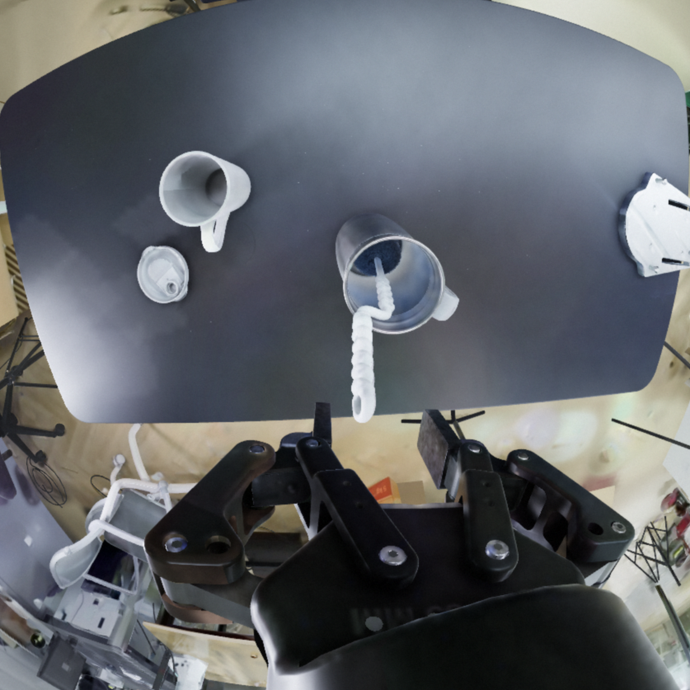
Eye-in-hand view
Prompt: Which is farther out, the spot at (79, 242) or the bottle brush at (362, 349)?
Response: The spot at (79, 242).

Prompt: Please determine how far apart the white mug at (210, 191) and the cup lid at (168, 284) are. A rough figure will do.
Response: 6 in.

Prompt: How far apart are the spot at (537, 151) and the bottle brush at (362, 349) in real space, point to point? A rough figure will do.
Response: 18 in.

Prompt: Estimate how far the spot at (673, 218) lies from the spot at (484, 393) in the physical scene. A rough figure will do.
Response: 20 in.

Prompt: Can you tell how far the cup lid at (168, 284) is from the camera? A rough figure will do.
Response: 20 in.

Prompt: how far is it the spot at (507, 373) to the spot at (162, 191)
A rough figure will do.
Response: 23 in.

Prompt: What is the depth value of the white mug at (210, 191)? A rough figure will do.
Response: 18 in.

